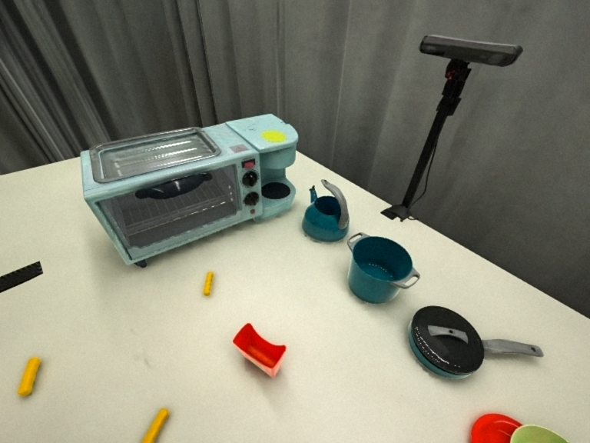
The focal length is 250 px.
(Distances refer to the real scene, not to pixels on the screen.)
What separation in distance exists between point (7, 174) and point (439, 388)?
1.290m

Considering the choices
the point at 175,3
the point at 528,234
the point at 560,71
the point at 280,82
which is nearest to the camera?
the point at 560,71

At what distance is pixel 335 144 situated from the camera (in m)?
1.089

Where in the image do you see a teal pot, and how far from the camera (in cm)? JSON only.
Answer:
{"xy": [389, 259], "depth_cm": 55.1}

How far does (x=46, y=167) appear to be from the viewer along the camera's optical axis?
0.858 m

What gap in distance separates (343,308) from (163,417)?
1.076ft

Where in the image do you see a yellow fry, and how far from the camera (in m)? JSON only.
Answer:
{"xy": [28, 384], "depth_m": 0.376}

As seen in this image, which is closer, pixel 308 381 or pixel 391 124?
pixel 308 381

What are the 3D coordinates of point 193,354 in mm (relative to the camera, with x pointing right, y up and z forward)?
(-169, -221, 425)

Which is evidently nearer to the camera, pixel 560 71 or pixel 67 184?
pixel 560 71

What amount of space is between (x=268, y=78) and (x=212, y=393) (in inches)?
48.82

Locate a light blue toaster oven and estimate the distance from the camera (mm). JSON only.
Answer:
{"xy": [190, 196], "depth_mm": 514}

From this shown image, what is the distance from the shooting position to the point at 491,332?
0.469 m

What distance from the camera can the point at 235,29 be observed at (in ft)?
3.846

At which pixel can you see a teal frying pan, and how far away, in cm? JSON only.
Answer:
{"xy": [508, 344], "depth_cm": 42.4}

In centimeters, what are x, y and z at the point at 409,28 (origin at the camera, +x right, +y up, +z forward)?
(31.0, 52.0, 68.7)

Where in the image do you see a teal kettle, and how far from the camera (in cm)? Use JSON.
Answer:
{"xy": [330, 213], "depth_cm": 70.9}

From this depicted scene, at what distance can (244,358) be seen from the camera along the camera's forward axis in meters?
0.423

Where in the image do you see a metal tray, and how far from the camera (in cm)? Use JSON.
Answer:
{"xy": [175, 151], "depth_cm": 54.1}

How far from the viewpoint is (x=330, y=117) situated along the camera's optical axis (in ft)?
3.535

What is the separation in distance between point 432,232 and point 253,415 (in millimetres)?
577

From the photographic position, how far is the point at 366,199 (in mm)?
771

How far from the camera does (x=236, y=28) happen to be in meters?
1.164
